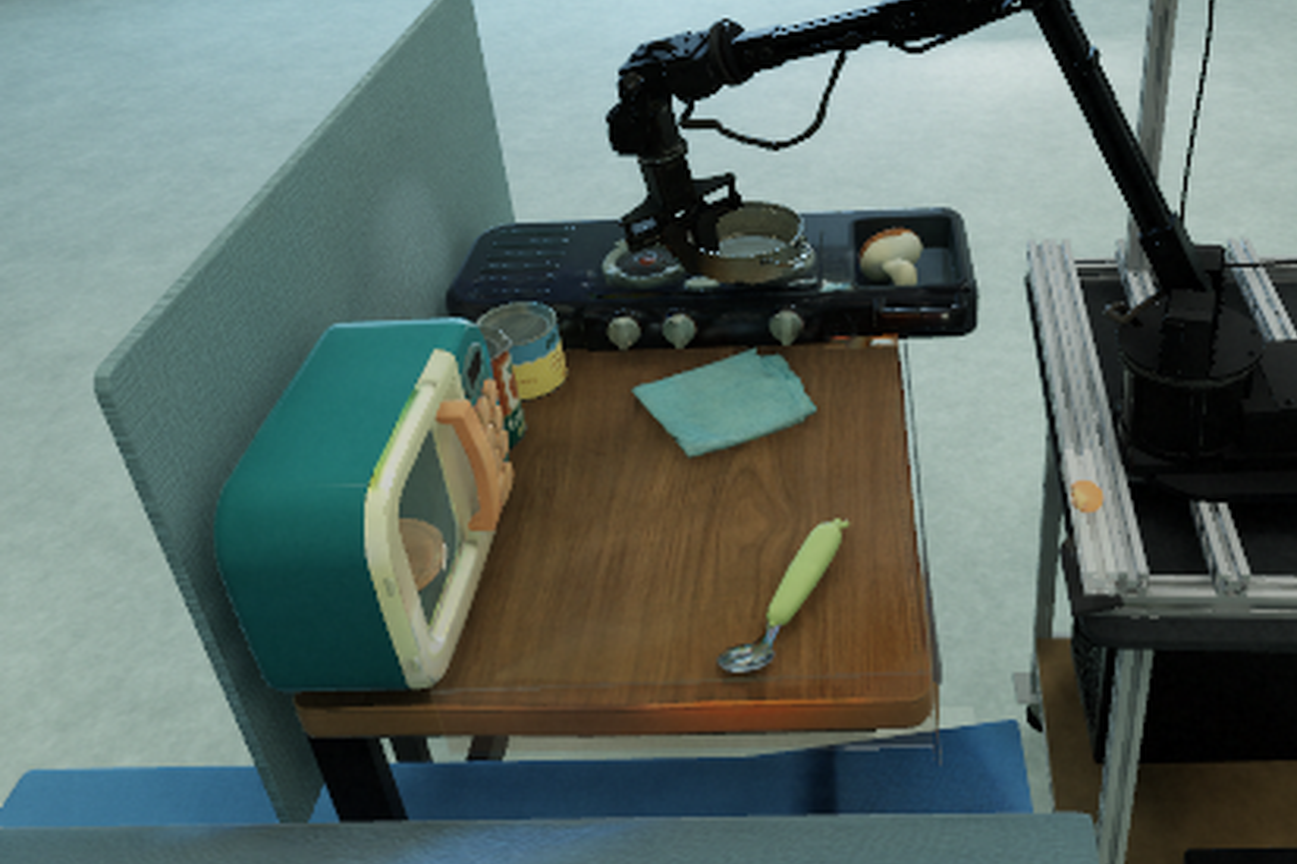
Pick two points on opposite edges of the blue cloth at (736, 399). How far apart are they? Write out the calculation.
Actual size ≈ 12.4 cm
Edge pixels: (661, 424), (800, 379)
Size in the image = √((800 - 661)² + (424 - 379)²) = 146 px
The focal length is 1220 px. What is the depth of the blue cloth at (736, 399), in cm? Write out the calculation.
Depth = focal length · actual size / size in the image = 1220 · 12.4 / 146 = 103.6 cm
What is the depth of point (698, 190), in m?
0.965
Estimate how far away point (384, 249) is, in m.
0.974
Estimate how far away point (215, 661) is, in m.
0.710
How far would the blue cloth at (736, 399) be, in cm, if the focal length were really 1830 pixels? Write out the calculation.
Depth = focal length · actual size / size in the image = 1830 · 12.4 / 146 = 155.4 cm
